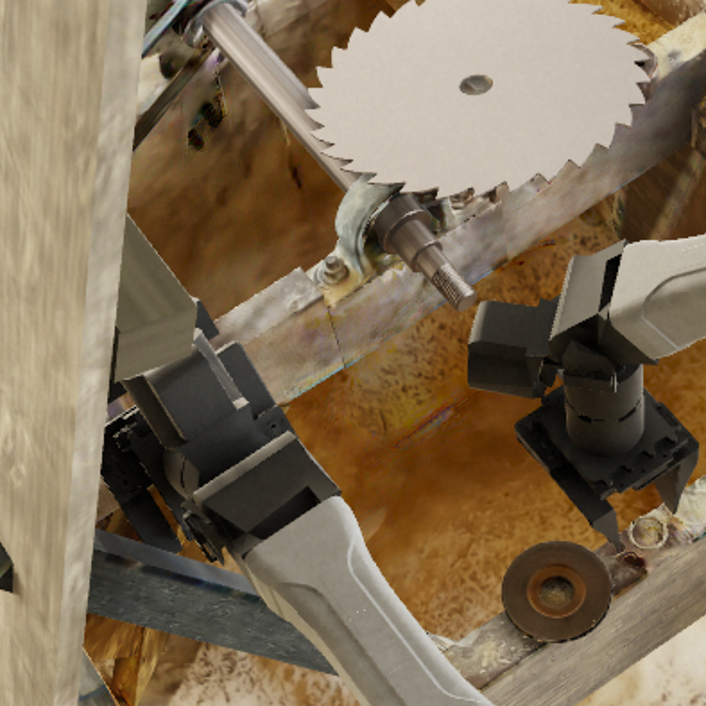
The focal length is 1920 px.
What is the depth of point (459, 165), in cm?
163.5
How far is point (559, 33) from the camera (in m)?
1.742
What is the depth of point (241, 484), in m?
1.086
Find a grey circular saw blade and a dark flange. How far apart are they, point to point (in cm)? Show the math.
Grey circular saw blade: at (430, 51), depth ≈ 175.4 cm
Dark flange: at (576, 574), depth ≈ 149.9 cm
Gap in the image plane ≈ 46.9 cm
Depth gap = 175.4 - 149.9 = 25.5 cm
Straight-line distance = √(gap in the image plane² + depth gap²) = √(46.9² + 25.5²) = 53.4 cm
